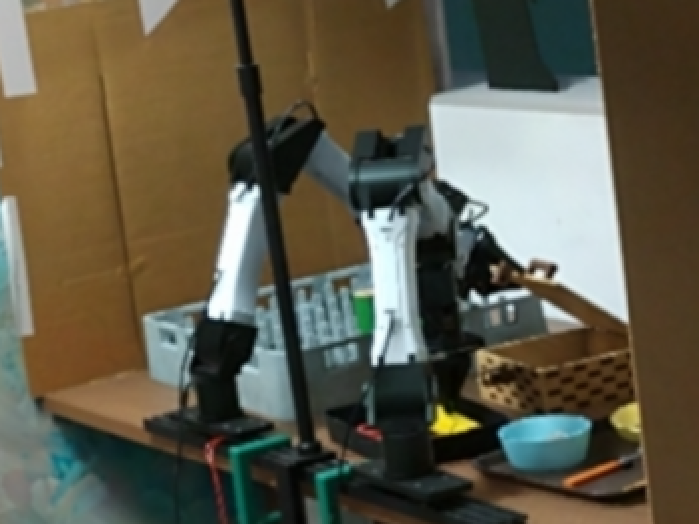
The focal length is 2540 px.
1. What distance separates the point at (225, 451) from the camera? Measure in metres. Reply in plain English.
3.57m.
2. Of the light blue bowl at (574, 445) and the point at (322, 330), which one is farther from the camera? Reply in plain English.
That would be the point at (322, 330).
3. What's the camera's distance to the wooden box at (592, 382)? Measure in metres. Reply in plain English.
Somewhere near 3.59m.
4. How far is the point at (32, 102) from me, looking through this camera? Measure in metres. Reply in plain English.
Maybe 4.05m.
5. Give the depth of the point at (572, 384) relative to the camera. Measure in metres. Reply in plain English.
It's roughly 3.57m from the lens.
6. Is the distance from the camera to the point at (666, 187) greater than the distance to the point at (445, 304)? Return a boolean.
False
